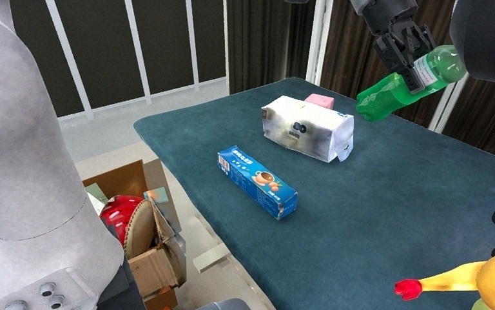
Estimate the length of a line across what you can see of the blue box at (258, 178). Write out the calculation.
Actual span ≈ 6.6 cm
Endpoints: (246, 192), (266, 169)
Apparent span = √((266 − 246)² + (192 − 169)²) = 30 px
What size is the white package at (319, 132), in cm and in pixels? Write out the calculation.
Actual span ≈ 24.2 cm
Endpoints: (262, 115), (353, 143)
Apparent span = √((353 − 262)² + (143 − 115)²) = 95 px
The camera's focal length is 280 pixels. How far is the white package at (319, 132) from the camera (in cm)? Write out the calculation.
Distance from the camera = focal length × actual span / apparent span = 280 × 24.2 / 95 = 71.3 cm
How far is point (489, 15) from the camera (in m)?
0.141
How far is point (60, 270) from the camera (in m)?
0.359
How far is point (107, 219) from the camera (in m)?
0.861
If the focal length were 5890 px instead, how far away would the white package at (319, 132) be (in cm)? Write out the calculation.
Distance from the camera = focal length × actual span / apparent span = 5890 × 24.2 / 95 = 1500.4 cm
